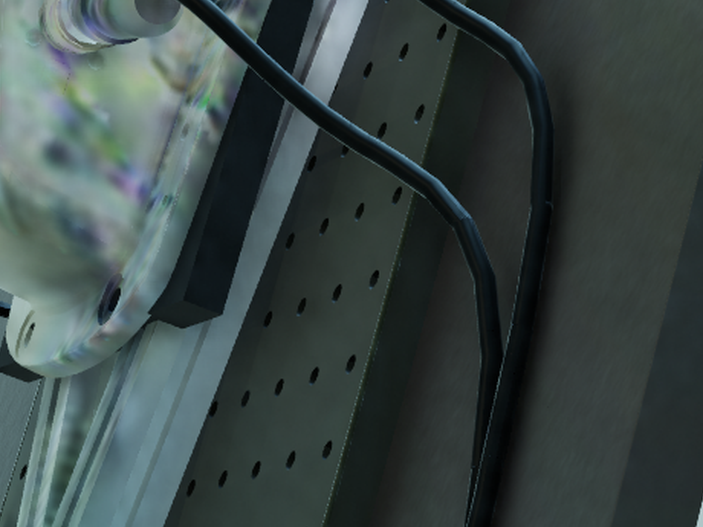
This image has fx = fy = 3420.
Estimate depth: pixel (234, 193). Measure in millimeters.
1017 mm
quick q: pixel (223, 151) under 500 mm from the cam?
no
Could you estimate how far pixel (228, 237) is from the camera in millimeters?
1014 mm
dist pixel (97, 174) to pixel (115, 19) in millimeters?
75 mm
What's the depth to pixel (3, 500) in millimeters?
1207 mm
